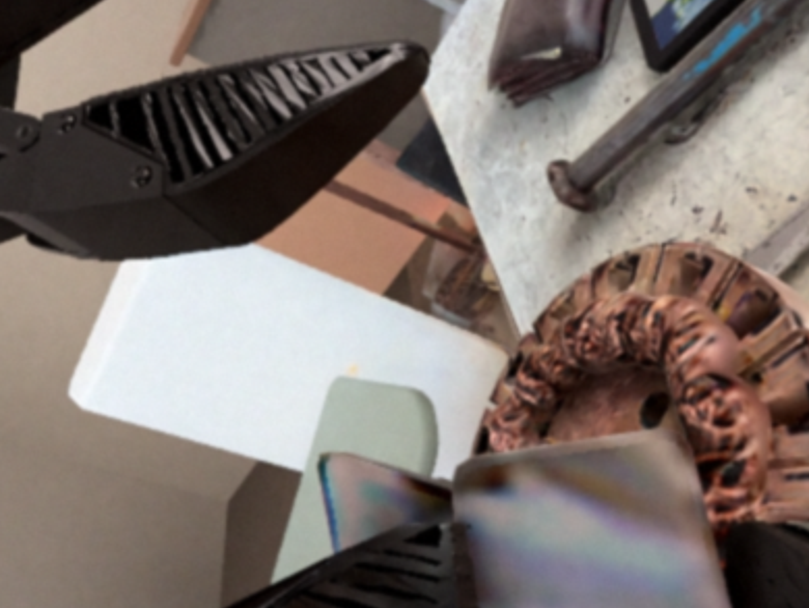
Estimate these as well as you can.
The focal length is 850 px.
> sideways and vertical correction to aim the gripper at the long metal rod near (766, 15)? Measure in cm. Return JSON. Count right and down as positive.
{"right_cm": 15.7, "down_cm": -7.2}
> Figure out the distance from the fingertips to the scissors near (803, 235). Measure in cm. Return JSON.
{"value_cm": 31.0}
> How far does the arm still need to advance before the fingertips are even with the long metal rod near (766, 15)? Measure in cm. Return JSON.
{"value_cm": 34.2}
